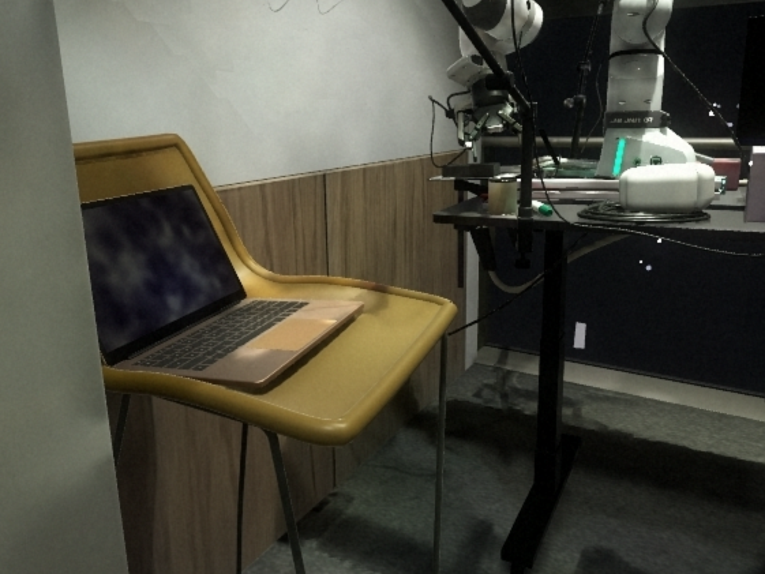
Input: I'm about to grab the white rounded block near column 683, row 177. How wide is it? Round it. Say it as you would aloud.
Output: three inches
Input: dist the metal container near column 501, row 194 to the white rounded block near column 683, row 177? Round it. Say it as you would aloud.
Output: thirteen inches
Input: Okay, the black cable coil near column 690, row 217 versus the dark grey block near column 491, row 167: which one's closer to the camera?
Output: the black cable coil
